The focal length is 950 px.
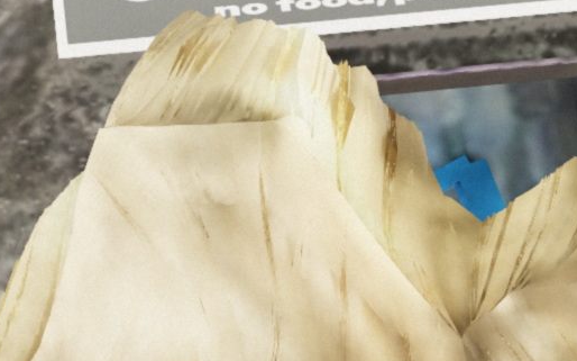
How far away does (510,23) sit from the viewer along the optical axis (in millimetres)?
289

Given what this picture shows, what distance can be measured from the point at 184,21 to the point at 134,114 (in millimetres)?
20

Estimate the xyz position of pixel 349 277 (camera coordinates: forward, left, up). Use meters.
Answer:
(0.095, -0.006, -0.010)

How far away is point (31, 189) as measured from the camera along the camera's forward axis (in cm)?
24.8

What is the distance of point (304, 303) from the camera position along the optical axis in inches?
3.65

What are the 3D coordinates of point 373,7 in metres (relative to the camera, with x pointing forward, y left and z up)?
(0.283, -0.023, 0.048)

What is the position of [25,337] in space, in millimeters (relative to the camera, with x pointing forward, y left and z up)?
(97, 28, -16)

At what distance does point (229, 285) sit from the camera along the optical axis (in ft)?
0.28

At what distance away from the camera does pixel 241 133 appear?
91 millimetres

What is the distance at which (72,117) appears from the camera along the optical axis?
0.26 meters

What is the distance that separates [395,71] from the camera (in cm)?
27.8

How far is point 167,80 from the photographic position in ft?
0.33

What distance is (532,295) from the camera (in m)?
0.08
